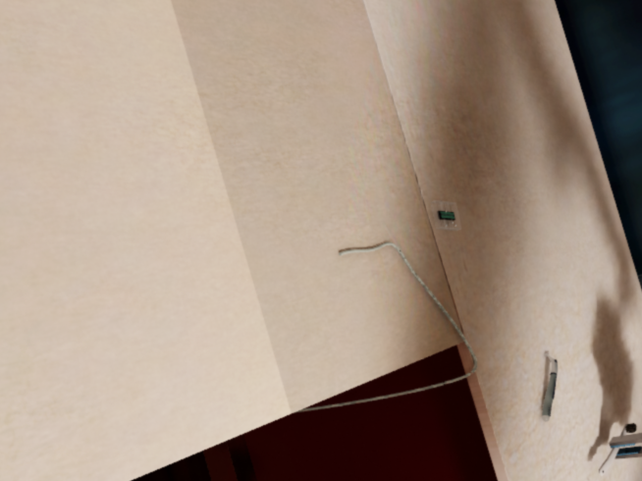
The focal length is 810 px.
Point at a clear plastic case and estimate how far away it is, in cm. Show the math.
Position in the image: (449, 207)
Edges: (442, 201), (449, 230)
Span in pixels = sqrt((449 - 442)**2 + (230 - 201)**2) = 30 px
Physical span ~ 4.6 cm
Depth = focal length * physical span / span in pixels = 810 * 4.6 / 30 = 124.2 cm
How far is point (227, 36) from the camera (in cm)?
93.5
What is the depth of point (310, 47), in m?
1.050
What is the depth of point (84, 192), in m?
0.741
